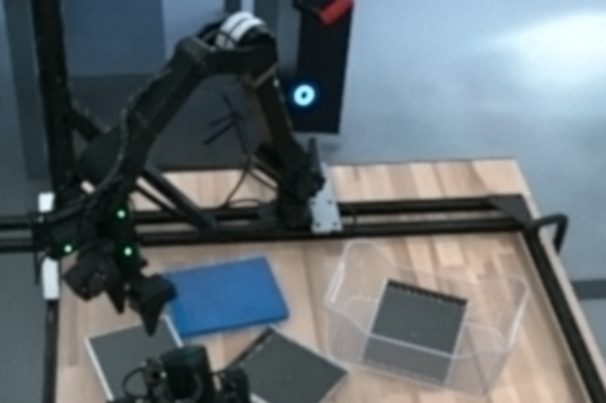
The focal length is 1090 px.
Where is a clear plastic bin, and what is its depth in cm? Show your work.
Position in the image: (481, 353)
Edge pixels: (324, 296), (517, 342)
Span in the image = √((517 - 324)² + (342 - 296)²) = 198 px
Physical span ≈ 26.8 cm
Depth = focal length · physical span / span in the image = 1090 · 26.8 / 198 = 147.5 cm
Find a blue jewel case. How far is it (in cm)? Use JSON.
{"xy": [242, 289], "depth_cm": 164.2}
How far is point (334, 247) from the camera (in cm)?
172.9
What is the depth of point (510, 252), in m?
1.721
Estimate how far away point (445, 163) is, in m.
1.882
